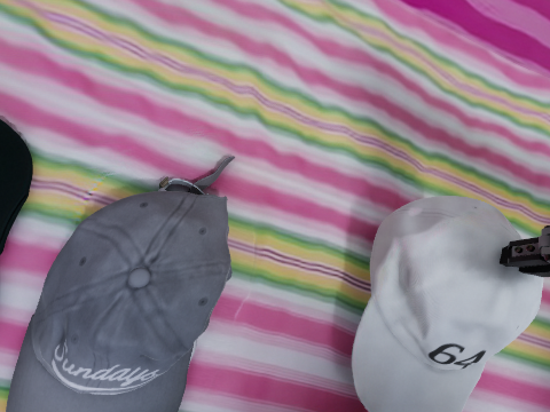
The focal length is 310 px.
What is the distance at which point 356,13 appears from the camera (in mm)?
550

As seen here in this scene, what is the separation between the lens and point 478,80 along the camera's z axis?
23.44 inches

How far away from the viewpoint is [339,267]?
41.9cm

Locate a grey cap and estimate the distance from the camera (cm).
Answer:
(142,274), 24.2 cm

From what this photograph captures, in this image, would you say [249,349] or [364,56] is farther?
[364,56]

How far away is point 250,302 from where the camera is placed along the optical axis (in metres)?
0.38

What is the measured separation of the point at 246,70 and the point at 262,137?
0.10m

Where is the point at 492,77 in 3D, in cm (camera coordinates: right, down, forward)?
(42.8, -25.4, 60.9)

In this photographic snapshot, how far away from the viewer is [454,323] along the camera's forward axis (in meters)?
0.30

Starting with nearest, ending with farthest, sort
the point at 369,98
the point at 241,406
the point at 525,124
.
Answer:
the point at 241,406 < the point at 369,98 < the point at 525,124

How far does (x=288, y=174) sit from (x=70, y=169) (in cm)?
25.8

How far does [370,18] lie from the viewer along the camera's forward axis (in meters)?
0.56

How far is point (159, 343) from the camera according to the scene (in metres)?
0.24

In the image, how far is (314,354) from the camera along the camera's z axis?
38.4 centimetres

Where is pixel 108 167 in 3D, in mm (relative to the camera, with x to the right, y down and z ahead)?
(-192, -44, 367)

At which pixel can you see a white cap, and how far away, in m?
(426, 283), 0.308 m

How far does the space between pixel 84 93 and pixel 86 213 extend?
0.489 feet

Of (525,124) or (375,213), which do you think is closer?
(375,213)

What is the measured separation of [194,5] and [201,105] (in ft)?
0.53
